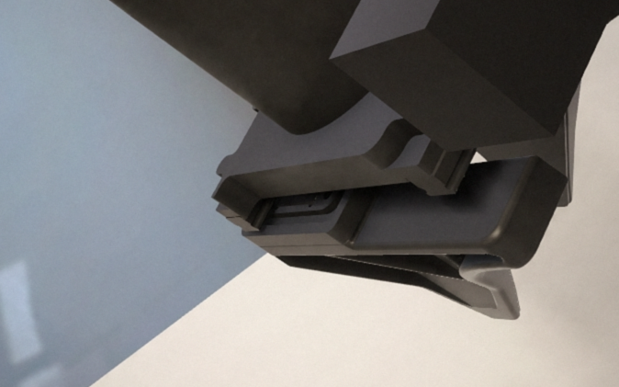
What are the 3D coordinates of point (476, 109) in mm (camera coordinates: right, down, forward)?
(24, -12, 156)

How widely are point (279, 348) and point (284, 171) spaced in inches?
14.58

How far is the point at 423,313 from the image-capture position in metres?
0.57

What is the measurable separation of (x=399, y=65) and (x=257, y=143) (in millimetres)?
114

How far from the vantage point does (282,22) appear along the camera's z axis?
0.22 m

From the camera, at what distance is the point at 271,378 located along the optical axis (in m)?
0.59

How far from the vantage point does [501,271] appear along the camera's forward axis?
28.0cm

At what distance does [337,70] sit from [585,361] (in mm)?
318

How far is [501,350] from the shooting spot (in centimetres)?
53.1

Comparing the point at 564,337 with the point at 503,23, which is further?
the point at 564,337

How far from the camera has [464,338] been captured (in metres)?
0.55

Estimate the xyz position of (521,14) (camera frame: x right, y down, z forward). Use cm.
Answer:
(2.9, -2.4, 15.1)

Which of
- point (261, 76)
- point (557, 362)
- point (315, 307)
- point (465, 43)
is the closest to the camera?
point (465, 43)

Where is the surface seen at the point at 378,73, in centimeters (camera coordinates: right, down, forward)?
(1.0, -1.7, 16.1)

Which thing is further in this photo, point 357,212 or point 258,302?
point 258,302

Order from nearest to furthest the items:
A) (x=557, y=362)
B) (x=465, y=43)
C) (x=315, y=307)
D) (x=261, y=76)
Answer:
(x=465, y=43), (x=261, y=76), (x=557, y=362), (x=315, y=307)

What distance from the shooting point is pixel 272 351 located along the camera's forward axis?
1.992 feet

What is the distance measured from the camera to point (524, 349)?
52.4 centimetres

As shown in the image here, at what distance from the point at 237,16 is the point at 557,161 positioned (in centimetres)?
12.5

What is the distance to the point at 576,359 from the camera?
1.660 feet

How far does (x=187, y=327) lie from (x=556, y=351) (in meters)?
0.23
